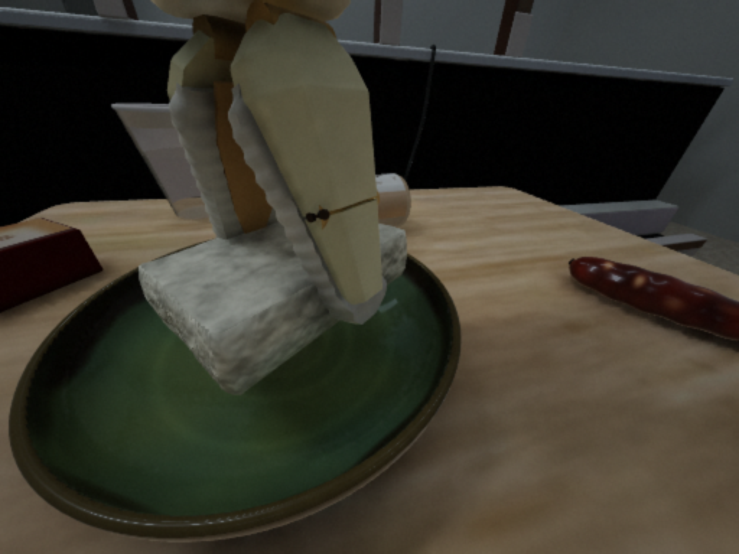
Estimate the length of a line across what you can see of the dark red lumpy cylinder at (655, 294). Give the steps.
True size ≈ 3.5 cm
Opposite edges: (649, 314), (663, 274)
Apparent size = √((663 − 649)² + (314 − 274)²) = 42 px
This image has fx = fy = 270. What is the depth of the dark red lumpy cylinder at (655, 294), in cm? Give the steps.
Distance = focal length × true size ÷ apparent size = 270 × 3.5 ÷ 42 = 22.5 cm
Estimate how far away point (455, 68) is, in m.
0.85
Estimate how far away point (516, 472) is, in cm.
12.6
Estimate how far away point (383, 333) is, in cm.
17.4
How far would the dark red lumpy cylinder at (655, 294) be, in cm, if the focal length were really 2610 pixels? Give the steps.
Distance = focal length × true size ÷ apparent size = 2610 × 3.5 ÷ 42 = 217.5 cm
